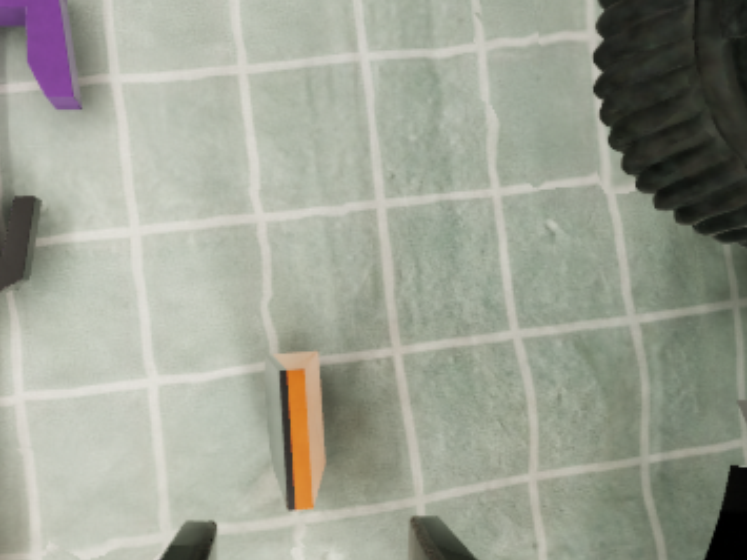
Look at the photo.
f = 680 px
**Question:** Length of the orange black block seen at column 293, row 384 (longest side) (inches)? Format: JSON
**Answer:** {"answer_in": 1.7}

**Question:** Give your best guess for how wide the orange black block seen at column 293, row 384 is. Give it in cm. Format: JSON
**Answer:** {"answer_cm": 1.7}

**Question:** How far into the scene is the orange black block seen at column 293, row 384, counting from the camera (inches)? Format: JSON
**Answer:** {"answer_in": 6.5}

